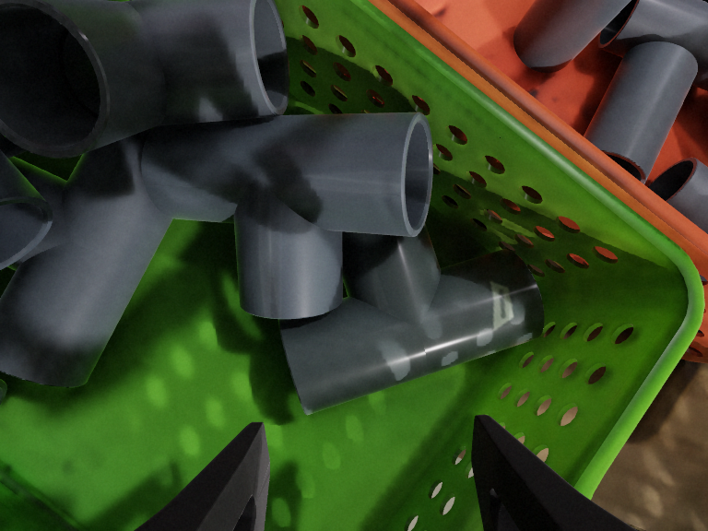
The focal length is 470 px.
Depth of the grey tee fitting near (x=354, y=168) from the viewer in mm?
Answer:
134
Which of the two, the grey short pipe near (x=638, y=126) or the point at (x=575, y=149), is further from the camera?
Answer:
grey short pipe near (x=638, y=126)
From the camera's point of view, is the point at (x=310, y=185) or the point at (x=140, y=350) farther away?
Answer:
point at (x=140, y=350)
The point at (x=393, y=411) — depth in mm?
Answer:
199
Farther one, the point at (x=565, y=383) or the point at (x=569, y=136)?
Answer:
point at (x=565, y=383)
